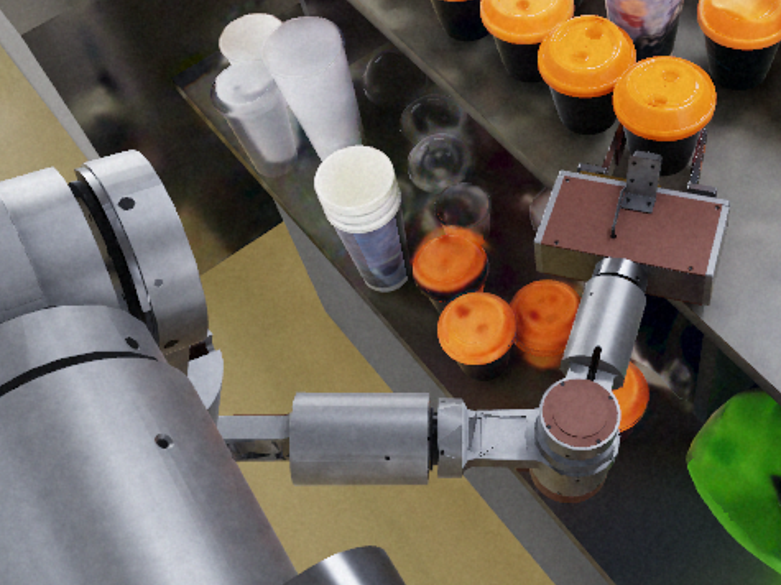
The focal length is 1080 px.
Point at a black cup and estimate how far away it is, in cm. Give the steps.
Pixel: (740, 61)
Edges: (707, 60), (770, 67)
Size in pixels = √((770 − 707)² + (67 − 60)²) = 63 px
Real size ≈ 6.1 cm
Distance from the camera = focal length × real size ÷ size in pixels = 1080 × 6.1 ÷ 63 = 104.6 cm
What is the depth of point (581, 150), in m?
1.034
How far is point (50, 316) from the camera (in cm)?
40.9
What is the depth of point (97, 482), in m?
0.362
